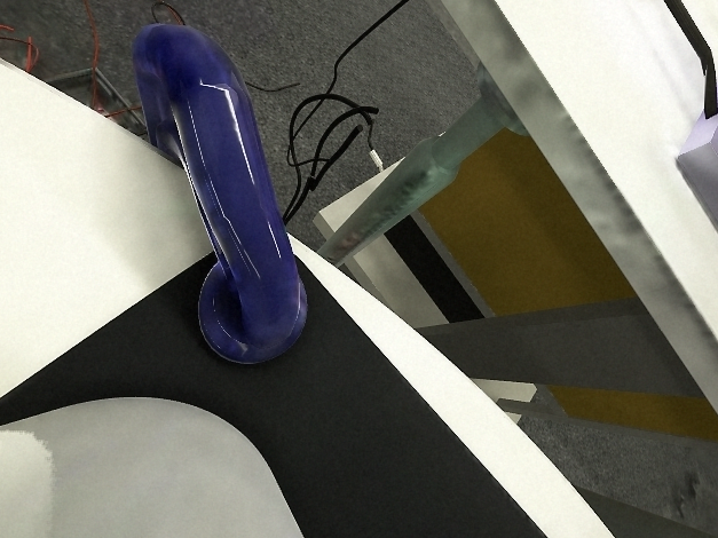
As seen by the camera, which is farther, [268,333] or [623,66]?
[623,66]

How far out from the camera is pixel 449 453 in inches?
4.02

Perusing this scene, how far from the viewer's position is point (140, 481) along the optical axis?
26 millimetres

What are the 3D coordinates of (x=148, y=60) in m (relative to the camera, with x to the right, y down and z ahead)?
(-0.050, -0.048, 0.072)

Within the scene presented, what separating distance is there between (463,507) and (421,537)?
18mm

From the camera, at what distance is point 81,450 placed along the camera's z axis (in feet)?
0.094

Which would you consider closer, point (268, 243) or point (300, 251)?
point (268, 243)

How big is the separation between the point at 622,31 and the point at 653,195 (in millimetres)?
118

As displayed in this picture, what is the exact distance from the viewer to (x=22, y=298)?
0.225ft

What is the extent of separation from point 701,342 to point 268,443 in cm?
22.2

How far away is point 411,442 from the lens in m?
0.098

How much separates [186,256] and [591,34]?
243mm

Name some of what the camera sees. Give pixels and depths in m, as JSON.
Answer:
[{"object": "blue curved rod", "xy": [222, 164], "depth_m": 0.060}]

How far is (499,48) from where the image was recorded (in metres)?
0.157

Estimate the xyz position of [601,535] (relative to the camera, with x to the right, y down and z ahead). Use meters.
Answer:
(0.101, 0.113, 0.124)

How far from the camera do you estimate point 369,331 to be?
0.343 feet

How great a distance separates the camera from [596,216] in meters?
0.167
